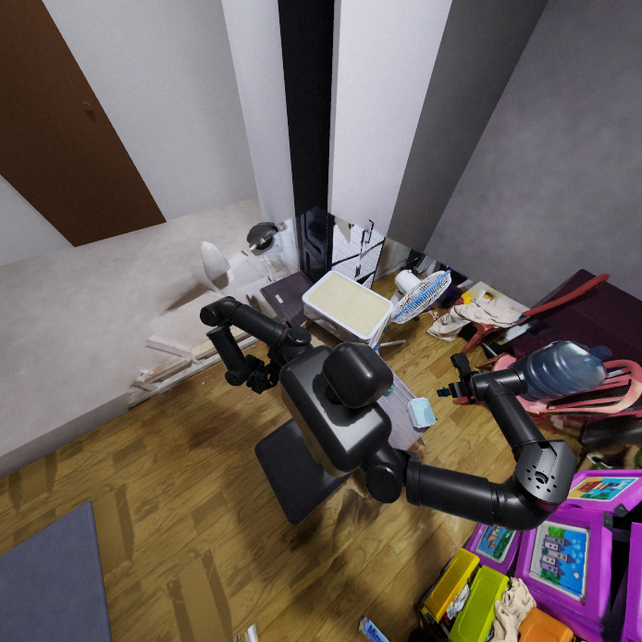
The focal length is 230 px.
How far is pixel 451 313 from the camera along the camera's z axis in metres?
1.882

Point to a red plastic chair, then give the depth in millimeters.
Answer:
(630, 398), 949 millimeters

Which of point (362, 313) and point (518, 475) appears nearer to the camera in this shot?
point (518, 475)

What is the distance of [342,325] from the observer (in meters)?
1.034

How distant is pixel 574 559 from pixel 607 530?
0.161m

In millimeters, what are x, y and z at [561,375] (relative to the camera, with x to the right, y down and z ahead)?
(1271, 298, 1147)

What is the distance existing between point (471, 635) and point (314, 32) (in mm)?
2177

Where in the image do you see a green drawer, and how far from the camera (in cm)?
(471, 627), 85.7 cm

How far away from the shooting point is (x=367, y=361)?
531 millimetres

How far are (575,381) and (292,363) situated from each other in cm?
147.4

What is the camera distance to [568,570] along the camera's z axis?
795mm

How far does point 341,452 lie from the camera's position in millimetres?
542

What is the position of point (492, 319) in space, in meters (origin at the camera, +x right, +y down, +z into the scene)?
(1.296, 0.008, 1.663)

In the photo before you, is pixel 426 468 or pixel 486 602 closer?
pixel 426 468

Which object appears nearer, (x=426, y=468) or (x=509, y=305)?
(x=426, y=468)

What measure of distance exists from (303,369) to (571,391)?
4.948 feet

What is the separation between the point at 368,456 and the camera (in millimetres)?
558

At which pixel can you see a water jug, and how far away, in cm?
[549, 375], 120.1 cm

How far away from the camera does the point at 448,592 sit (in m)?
1.002

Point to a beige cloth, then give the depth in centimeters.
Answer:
[477,303], 173.0 centimeters

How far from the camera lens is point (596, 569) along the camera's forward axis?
2.365 feet
